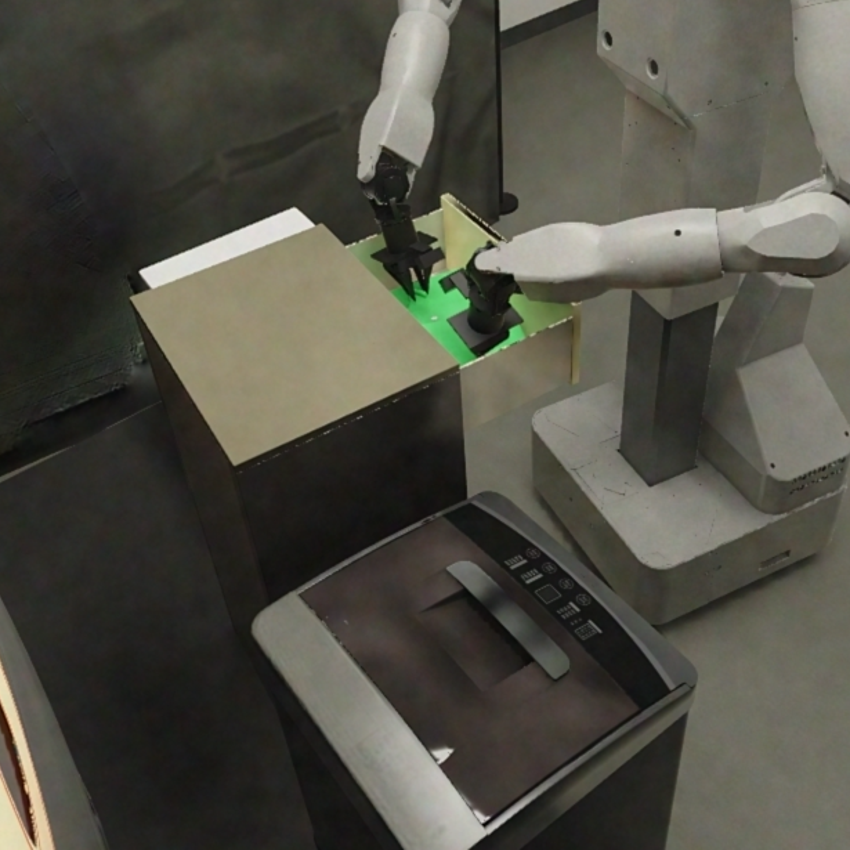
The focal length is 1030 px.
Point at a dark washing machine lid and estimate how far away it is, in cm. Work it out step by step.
Position in the image: (427, 633)
Opposite edges: (385, 546), (561, 768)
Size in pixels = sqrt((561 - 385)**2 + (768 - 546)**2) = 283 px
Actual size ~ 40.6 cm
Distance from the camera = focal length * actual size / size in pixels = 1030 * 40.6 / 283 = 147.8 cm
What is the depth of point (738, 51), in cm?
152.9
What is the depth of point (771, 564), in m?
2.157
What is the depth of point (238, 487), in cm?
139.4
